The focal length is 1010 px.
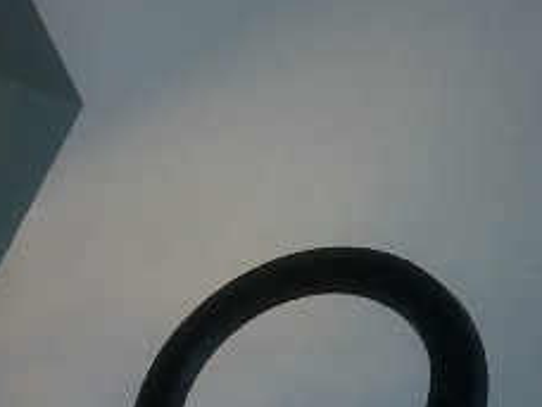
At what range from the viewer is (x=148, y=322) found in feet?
4.712

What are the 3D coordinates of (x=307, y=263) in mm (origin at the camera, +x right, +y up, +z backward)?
(32, -52, -873)

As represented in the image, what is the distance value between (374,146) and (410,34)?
168 millimetres

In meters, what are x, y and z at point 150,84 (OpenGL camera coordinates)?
(-0.141, 0.138, -1.200)

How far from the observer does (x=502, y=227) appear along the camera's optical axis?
1618 mm

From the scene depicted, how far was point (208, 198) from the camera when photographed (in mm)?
1340

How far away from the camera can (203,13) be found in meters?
1.171

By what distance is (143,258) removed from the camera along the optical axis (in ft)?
4.458

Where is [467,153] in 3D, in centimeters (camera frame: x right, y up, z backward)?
(28.4, 7.1, -148.2)

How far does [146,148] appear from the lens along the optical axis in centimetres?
125.2

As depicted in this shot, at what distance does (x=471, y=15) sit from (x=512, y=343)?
2.398ft

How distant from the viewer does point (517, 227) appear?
5.354ft

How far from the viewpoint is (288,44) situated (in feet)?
4.077

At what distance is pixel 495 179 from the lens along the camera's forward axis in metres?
1.541
